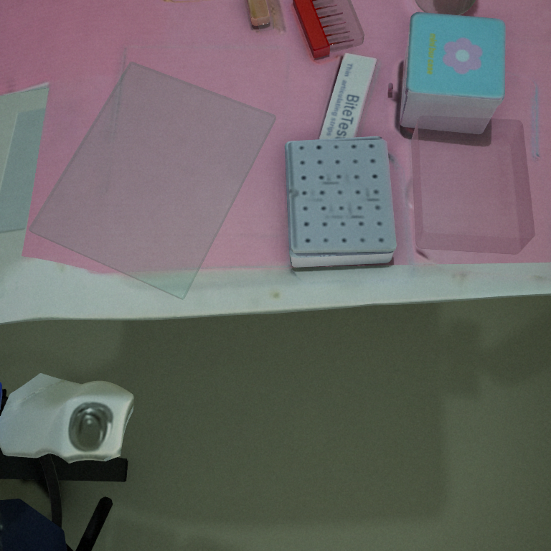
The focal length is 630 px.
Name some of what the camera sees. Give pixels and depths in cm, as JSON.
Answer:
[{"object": "clear plastic box", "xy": [473, 176], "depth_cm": 30.0}, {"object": "light blue square box", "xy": [446, 64], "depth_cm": 30.3}, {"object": "light grey bur block", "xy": [322, 225], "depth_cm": 30.1}, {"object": "tan rectangular block", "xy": [257, 8], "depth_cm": 35.5}, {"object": "white articulating paper booklet", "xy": [354, 69], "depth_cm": 34.5}, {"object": "clear rectangular plate", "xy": [179, 185], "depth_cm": 32.6}]

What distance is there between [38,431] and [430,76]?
0.879 feet

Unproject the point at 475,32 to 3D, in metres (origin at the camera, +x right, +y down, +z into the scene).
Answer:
(0.098, -0.119, 0.308)

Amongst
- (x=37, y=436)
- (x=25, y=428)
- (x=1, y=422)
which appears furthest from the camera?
(x=1, y=422)

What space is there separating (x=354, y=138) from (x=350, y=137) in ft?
0.045

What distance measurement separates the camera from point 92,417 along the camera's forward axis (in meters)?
0.291

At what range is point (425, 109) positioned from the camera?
12.33 inches

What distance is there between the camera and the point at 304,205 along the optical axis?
30.4cm

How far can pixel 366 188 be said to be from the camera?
12.03 inches

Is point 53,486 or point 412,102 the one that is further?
point 53,486

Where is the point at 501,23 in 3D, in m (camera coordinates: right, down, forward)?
(0.111, -0.124, 0.309)

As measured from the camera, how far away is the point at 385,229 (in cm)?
29.8

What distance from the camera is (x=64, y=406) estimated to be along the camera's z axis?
0.300 metres

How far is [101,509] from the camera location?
45.04 inches

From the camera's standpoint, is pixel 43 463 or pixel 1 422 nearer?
pixel 1 422

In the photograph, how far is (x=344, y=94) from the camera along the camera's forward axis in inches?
13.41

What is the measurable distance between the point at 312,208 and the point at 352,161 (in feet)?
0.105

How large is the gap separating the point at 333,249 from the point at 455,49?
0.378 feet
